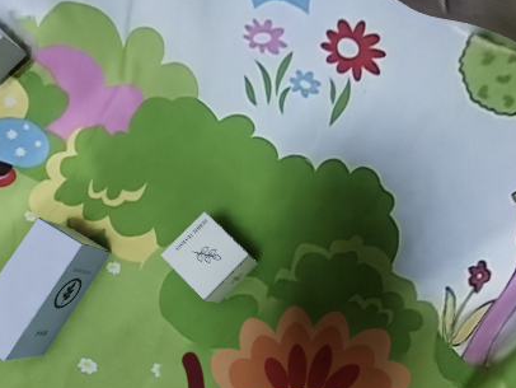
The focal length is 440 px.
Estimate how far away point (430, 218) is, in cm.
29.4
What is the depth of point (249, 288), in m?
0.31
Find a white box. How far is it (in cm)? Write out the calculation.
Pixel: (9, 305)
Endpoints: (1, 269), (69, 315)
Size in pixels = √((69 - 1)² + (315 - 269)²) = 82 px
Real size ≈ 5.2 cm
Depth = focal length · real size / size in pixels = 440 · 5.2 / 82 = 27.9 cm
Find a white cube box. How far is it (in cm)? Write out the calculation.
Pixel: (219, 267)
Endpoints: (186, 281), (231, 236)
Size in pixels = √((231 - 186)² + (281 - 236)²) = 64 px
Real size ≈ 3.9 cm
Depth = focal length · real size / size in pixels = 440 · 3.9 / 64 = 26.8 cm
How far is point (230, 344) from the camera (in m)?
0.30
